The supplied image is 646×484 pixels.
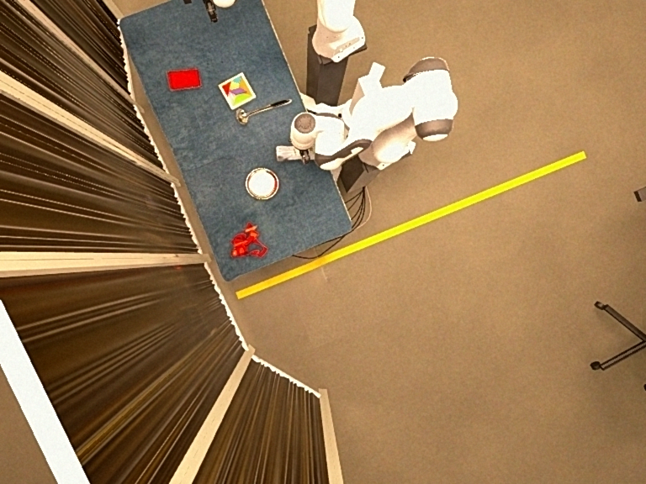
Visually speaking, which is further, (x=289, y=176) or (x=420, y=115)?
(x=289, y=176)

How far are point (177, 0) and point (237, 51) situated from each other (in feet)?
1.09

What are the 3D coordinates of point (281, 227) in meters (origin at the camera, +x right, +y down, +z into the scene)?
(-0.177, -0.063, 1.794)

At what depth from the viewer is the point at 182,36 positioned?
70.53 inches

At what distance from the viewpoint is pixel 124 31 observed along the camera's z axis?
1780mm

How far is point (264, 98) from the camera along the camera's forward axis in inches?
70.97

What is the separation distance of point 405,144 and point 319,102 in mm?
1035

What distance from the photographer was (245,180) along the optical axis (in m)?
1.79

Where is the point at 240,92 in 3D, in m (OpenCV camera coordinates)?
(-0.347, -0.635, 1.783)

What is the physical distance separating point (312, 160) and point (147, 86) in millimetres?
762

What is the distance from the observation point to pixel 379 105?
1.14 meters

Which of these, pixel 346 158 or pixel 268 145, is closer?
pixel 346 158

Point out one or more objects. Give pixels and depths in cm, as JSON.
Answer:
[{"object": "metal ladle", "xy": [242, 118], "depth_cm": 178.7}, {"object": "red ribbon", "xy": [240, 247], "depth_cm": 173.9}, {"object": "silver metal plate", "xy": [265, 178], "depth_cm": 179.4}, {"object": "red case", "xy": [190, 75], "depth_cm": 178.0}]

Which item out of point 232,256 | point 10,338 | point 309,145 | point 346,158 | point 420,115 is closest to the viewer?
point 10,338

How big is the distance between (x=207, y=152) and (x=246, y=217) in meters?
0.32

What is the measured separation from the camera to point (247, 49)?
1804 millimetres

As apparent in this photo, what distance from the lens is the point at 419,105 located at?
1.13 metres

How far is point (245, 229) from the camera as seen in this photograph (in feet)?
5.79
